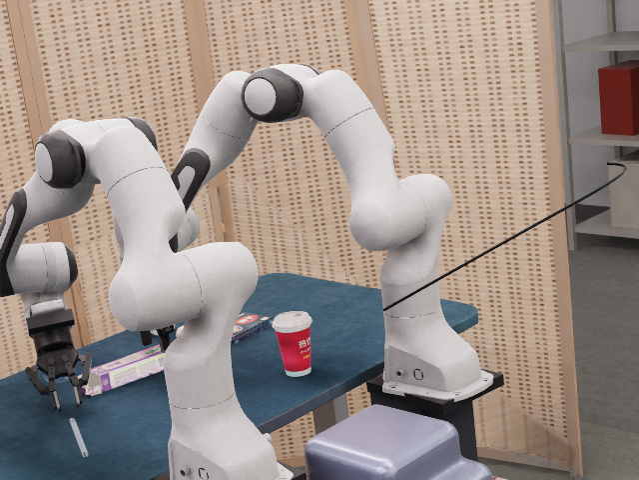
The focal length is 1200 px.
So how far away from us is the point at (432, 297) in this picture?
About 2.26 metres
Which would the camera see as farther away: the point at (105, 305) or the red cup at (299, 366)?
The point at (105, 305)
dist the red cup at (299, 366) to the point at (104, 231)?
About 1.00 metres
